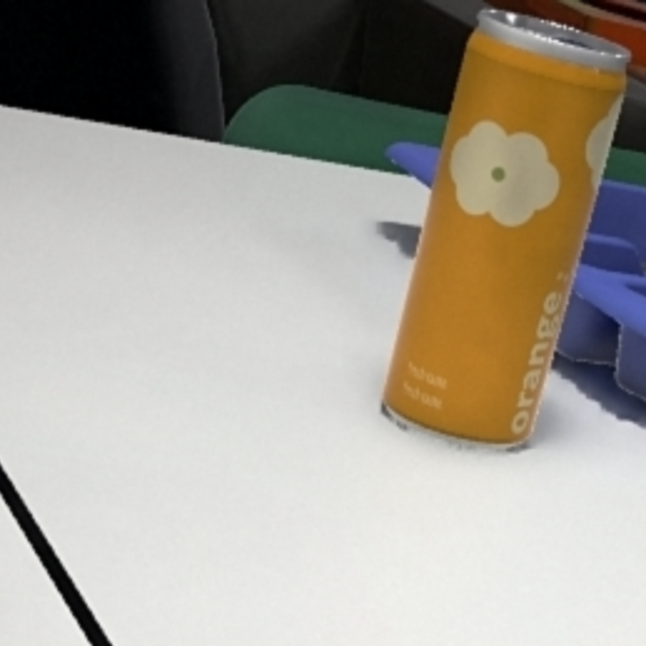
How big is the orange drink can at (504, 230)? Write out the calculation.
Real span ≈ 15.2 cm
Edge pixels: (452, 443), (556, 25)
Apparent span = sqrt((556 - 452)^2 + (443 - 25)^2) = 431 px
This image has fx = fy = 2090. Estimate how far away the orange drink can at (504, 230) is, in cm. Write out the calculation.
Depth = focal length * real span / apparent span = 2090 * 15.2 / 431 = 73.7 cm
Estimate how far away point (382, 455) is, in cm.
72.5
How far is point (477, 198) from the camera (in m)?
0.726
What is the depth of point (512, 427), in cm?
76.2
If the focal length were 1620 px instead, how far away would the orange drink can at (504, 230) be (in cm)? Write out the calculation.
Depth = focal length * real span / apparent span = 1620 * 15.2 / 431 = 57.1 cm
